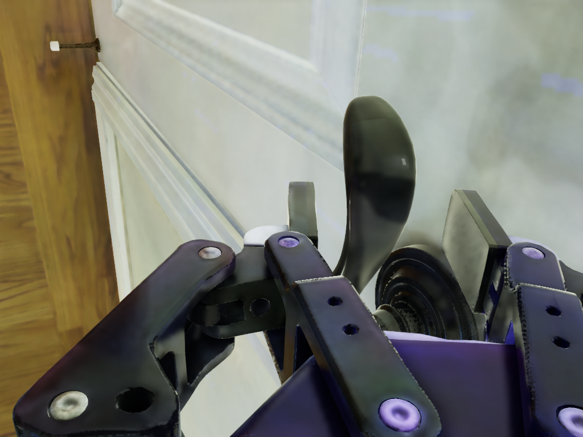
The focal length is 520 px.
Q1. Give me the range from the camera to pixel <563, 399>. Don't use digits.
A1. Three inches

Q2. Give me the range from the camera to pixel <324, 236>. Don't use digits.
A2. Twelve inches

Q3. Give me the range from the camera to pixel <269, 150>. Don't use digits.
A3. Fourteen inches

Q4. Give me the range from the camera to pixel <61, 262>. Don't use digits.
A4. Forty-three inches

